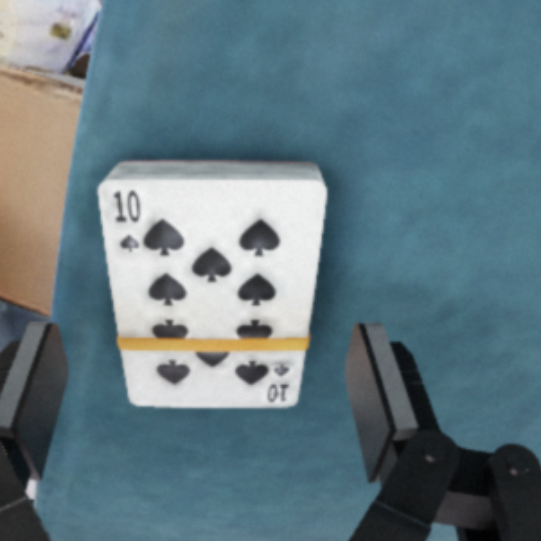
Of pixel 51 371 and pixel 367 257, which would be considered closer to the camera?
pixel 51 371

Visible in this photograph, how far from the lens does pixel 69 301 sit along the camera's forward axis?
0.545ft

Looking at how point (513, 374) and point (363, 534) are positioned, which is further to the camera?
point (513, 374)

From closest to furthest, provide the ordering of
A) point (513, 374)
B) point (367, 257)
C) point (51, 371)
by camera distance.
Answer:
1. point (51, 371)
2. point (367, 257)
3. point (513, 374)

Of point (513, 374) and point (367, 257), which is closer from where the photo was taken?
point (367, 257)

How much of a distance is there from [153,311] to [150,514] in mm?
162

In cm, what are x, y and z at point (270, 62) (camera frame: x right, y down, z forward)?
(0.1, -5.3, 12.6)

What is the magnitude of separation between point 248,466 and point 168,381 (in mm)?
86

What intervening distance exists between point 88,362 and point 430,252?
12.6cm

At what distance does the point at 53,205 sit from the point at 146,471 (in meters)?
0.312

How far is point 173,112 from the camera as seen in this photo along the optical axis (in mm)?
132

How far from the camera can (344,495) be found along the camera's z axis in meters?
0.253

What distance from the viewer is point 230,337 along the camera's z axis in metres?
0.156

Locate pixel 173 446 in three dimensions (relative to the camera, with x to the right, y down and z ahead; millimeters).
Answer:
(-41, 77, 217)

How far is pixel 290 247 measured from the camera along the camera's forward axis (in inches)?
5.47

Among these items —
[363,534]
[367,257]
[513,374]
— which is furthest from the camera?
[513,374]

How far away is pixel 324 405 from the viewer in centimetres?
20.6

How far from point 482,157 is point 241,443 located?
14.9 centimetres

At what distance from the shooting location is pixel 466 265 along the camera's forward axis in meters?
0.170

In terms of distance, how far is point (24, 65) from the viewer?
1.345 ft

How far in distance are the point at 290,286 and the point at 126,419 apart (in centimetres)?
10.3

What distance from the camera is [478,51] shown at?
0.127 metres

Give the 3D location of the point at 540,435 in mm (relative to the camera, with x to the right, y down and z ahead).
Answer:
(142, 87, 242)
